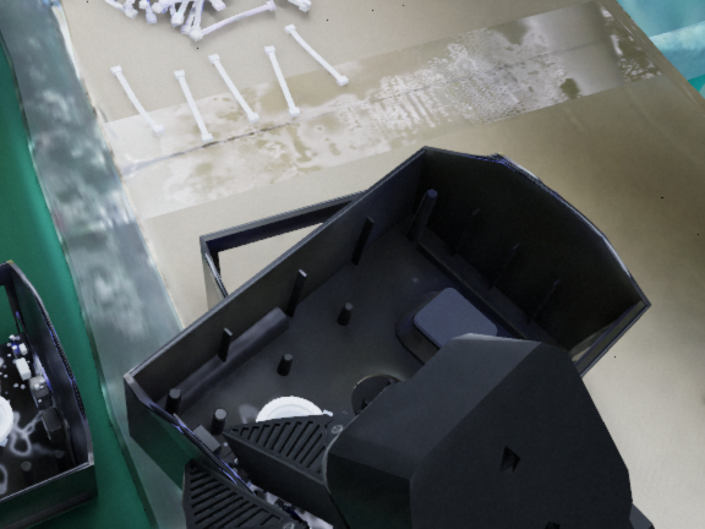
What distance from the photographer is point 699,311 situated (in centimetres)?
68.7

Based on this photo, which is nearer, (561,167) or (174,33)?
(561,167)

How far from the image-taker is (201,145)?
737mm

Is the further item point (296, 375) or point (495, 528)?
point (296, 375)

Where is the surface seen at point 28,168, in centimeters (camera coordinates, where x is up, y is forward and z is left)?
(6.3, 72.3, 21.3)

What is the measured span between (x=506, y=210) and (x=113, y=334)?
25.4 centimetres

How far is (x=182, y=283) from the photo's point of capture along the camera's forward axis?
0.665 m

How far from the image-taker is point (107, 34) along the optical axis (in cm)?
79.6

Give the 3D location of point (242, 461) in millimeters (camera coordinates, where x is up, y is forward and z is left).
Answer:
(-75, 419, 42)

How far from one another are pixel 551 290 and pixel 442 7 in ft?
1.297

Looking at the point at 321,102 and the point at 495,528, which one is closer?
the point at 495,528

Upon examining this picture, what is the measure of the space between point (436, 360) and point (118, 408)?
0.418 meters

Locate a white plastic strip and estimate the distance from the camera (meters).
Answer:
[272, 52], 0.796 meters

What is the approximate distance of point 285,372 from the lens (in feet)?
1.622

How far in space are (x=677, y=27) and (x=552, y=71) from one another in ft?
2.897

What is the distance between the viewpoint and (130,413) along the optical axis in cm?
45.2

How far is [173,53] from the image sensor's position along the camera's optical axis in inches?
31.10

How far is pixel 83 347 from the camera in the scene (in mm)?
642
